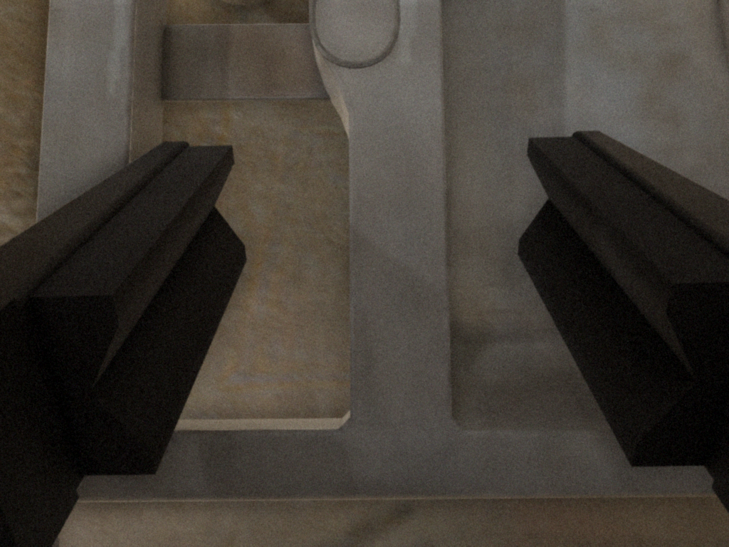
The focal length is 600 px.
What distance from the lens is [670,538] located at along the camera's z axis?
14.0cm

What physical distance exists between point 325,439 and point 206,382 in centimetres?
5.3

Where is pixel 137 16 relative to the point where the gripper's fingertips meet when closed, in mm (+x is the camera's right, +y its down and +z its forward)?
(-44, -33, 1)

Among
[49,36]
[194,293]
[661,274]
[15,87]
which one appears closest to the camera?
[661,274]

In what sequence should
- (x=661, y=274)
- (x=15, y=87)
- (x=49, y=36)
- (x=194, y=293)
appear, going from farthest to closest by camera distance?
(x=15, y=87)
(x=49, y=36)
(x=194, y=293)
(x=661, y=274)

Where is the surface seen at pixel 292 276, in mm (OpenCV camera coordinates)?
(-19, 1, 161)

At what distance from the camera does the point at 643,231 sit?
6.4 centimetres

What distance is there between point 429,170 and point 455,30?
0.209 ft

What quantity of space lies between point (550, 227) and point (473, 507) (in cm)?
7.8

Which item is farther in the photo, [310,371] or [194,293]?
[310,371]

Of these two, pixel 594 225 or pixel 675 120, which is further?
pixel 675 120

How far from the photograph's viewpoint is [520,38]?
150 mm

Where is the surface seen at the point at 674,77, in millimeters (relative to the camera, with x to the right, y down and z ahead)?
(76, -48, 148)

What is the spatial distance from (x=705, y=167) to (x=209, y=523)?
0.14 meters

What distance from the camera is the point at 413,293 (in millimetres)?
102

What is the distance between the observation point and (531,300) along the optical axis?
135 millimetres

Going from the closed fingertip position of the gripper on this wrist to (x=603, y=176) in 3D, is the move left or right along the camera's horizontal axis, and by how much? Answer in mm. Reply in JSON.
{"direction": "right", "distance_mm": 29}

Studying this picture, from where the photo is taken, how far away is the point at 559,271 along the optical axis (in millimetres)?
91

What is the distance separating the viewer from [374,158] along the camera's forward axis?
105 millimetres

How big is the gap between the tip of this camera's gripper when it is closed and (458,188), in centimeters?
3.8

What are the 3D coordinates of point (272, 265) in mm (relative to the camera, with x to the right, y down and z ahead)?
(-24, -2, 160)

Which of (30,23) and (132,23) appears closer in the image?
(132,23)

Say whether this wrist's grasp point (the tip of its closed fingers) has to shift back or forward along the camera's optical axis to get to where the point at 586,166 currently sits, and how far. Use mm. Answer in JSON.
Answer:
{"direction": "back", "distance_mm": 24}

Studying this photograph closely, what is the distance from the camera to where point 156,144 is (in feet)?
0.39

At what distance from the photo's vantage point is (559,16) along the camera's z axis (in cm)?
15.1

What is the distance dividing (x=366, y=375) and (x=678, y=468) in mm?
53

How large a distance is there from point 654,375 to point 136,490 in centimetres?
7.9
